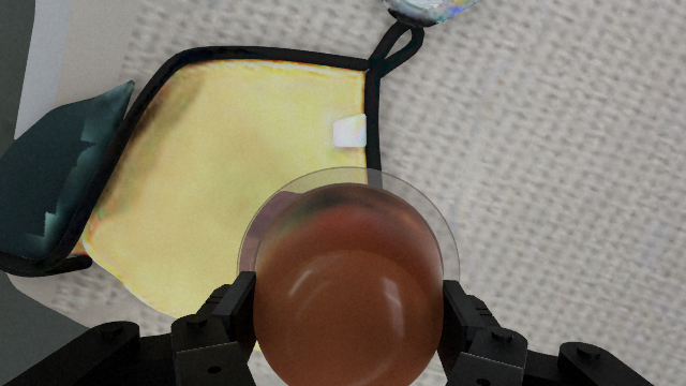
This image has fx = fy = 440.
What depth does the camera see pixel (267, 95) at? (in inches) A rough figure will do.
11 inches.
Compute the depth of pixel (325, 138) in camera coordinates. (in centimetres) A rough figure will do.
27 centimetres.
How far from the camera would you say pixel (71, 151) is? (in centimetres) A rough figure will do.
26 centimetres.
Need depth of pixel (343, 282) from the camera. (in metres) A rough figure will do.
0.13 metres.
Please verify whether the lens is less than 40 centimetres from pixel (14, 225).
Yes.
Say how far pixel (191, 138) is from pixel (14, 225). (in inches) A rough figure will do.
5 inches.
